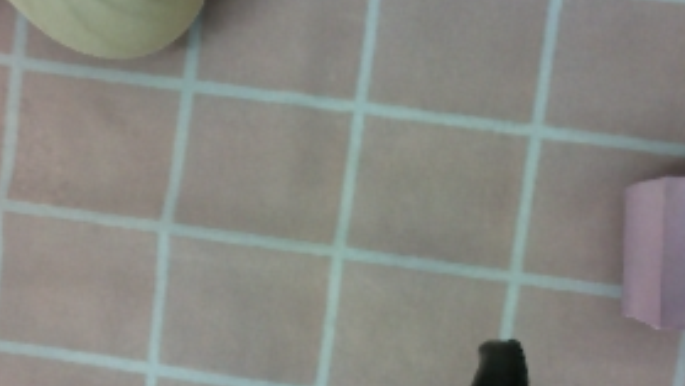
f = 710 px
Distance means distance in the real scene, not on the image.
**Work out how far the spot at [6, 129] is from the spot at [232, 82]. Spell it out.**
Sixty-four millimetres.

**By how much does the camera's distance to the spot at [546, 143] exceed its distance to the spot at [661, 202]? Spell it out.**
Thirty-seven millimetres.

**Need depth of the spot at [639, 161] from the camera. Spell it out.**
One hundred eighty-one millimetres.

**Is the separation between the spot at [651, 372] and the camera under 400 millimetres? (Y/N)**
Y.

**What is the distance between the spot at [651, 372] and the spot at [379, 148], measured point to point? Spell it out.**
Ninety-four millimetres.

**How far from the camera would you say the spot at [232, 82] is? Spell it out.**
One hundred ninety-eight millimetres.

**Estimate depth: the spot at [6, 129]. Spell it out.**
Two hundred six millimetres.

**depth of the spot at [379, 148]
Spell it out.**
One hundred ninety-one millimetres.

